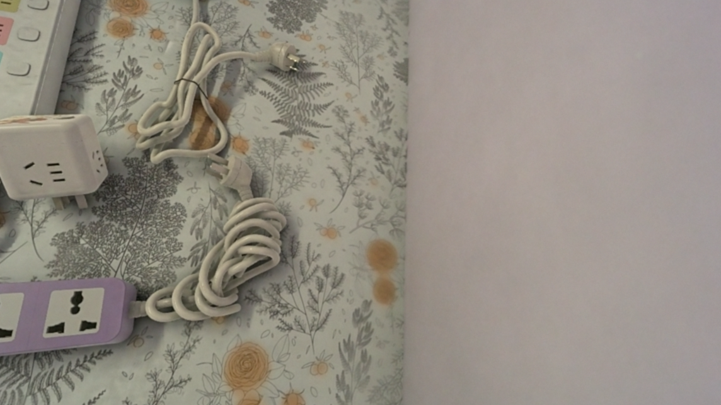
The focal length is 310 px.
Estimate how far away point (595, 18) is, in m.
0.198
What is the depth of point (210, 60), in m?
0.342
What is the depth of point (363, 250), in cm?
35.9
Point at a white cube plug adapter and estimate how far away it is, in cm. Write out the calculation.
Position in the image: (50, 152)
Edges: (33, 115), (61, 210)
Apparent size = √((61 − 33)² + (210 − 115)²) = 99 px
Real size ≈ 7.9 cm
Distance = focal length × real size / apparent size = 310 × 7.9 / 99 = 24.7 cm
